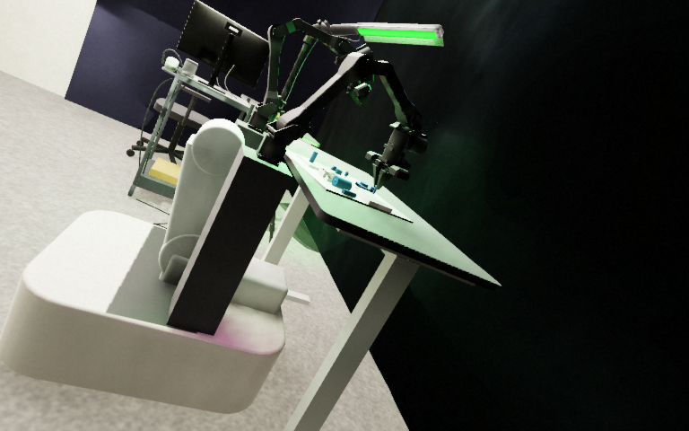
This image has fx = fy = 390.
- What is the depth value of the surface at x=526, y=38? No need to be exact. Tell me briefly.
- Maybe 2.0 meters.
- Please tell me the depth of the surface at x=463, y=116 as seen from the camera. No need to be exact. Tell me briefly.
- 2.2 meters from the camera.
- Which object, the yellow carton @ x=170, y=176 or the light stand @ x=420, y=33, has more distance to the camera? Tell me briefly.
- The yellow carton is further away.
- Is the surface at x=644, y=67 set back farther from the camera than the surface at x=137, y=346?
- Yes
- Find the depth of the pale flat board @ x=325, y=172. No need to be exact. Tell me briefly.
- Depth: 1.2 meters.
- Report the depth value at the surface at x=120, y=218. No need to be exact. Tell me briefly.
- Depth: 1.5 meters.
